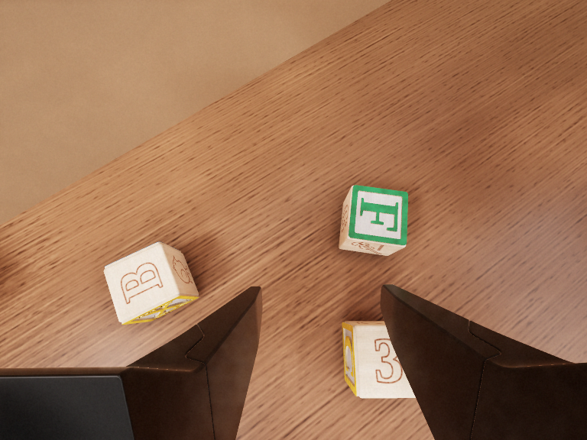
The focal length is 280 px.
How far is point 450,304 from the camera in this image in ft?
0.518

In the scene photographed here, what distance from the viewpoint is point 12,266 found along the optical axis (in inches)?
6.44

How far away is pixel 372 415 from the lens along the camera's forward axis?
0.142 meters

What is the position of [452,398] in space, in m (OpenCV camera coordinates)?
(0.037, 0.042, 0.065)

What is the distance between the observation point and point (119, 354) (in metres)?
0.150

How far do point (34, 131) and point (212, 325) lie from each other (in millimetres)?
148

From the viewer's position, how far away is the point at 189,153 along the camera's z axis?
0.186 m

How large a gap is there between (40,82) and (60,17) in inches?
1.22

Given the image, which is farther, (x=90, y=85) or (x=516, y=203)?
(x=516, y=203)

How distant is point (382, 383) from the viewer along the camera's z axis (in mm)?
120

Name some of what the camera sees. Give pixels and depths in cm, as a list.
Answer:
- cube [385, 233]: 13.9 cm

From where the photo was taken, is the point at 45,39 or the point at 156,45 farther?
the point at 156,45

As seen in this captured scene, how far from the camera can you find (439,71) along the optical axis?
0.677 feet

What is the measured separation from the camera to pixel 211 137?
7.45 inches

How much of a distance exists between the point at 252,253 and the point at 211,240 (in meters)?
0.027

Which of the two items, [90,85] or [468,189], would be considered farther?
[468,189]

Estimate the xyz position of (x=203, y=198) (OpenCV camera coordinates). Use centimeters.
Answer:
(-5.7, -1.3, 17.6)

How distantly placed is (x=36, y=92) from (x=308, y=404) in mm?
199
